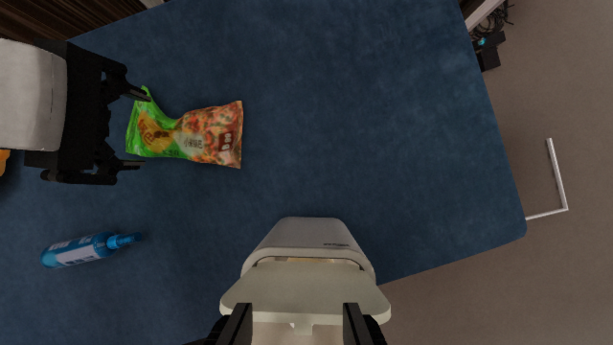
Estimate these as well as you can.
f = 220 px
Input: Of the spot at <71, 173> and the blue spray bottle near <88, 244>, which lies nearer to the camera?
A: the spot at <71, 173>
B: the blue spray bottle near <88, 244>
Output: A
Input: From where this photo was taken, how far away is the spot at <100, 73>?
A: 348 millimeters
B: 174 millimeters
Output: B
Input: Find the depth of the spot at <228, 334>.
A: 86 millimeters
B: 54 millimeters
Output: A
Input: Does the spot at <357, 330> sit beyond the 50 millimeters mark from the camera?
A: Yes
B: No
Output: A
